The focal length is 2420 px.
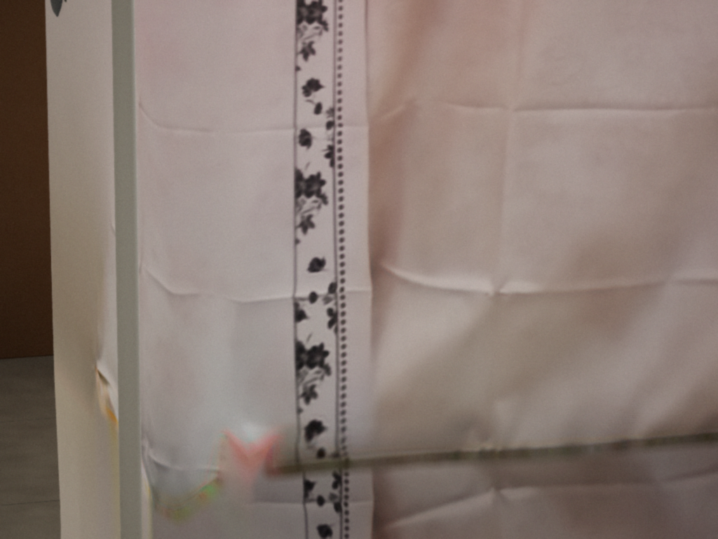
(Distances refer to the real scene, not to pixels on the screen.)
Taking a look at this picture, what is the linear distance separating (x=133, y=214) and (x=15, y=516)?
2.558m

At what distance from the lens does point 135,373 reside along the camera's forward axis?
236.8 centimetres

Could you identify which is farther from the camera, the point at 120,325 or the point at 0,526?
the point at 0,526

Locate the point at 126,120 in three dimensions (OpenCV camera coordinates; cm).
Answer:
(-22.3, -14.3, 231.4)

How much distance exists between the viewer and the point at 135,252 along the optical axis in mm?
2345

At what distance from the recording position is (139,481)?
2392 millimetres

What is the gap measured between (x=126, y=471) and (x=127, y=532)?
63 mm

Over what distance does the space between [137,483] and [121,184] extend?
300 mm

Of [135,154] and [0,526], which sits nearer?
[135,154]

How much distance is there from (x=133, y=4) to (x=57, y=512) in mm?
2655

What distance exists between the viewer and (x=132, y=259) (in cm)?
234.3

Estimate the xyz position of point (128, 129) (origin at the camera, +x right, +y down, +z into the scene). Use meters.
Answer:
(-0.221, -0.134, 2.316)

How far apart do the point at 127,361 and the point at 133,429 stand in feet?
0.227

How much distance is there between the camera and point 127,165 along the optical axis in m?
2.323

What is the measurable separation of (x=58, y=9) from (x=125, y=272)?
0.837 metres

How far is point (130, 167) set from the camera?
2.325 m

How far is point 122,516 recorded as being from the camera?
239.8cm

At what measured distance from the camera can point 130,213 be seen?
2333mm

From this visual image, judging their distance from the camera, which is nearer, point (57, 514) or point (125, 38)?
point (125, 38)

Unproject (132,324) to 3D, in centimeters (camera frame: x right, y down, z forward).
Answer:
(-22.1, 5.4, 235.6)

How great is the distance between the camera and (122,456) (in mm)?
2384
